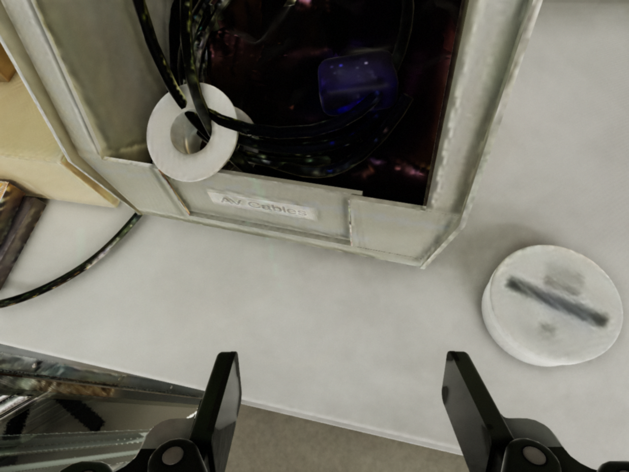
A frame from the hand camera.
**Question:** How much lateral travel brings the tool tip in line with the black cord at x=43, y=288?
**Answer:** Left by 194 millimeters.

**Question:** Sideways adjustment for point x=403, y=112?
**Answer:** Right by 33 millimeters.

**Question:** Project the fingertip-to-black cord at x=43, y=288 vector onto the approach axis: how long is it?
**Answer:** ~120 millimeters.

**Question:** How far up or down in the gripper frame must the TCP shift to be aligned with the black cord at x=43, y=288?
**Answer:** Down by 39 millimeters.

